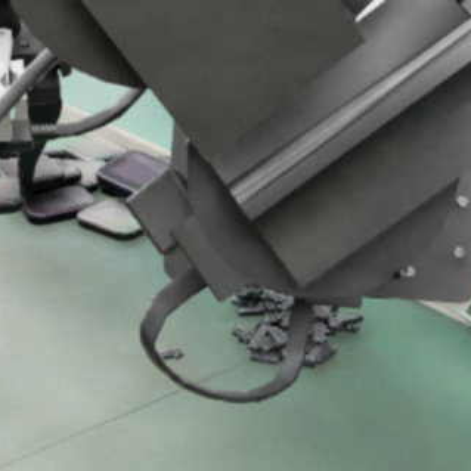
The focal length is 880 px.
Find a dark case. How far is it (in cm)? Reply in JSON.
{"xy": [50, 208], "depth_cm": 53.5}
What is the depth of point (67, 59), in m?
0.156
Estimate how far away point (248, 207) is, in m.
0.179
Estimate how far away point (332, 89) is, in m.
0.181
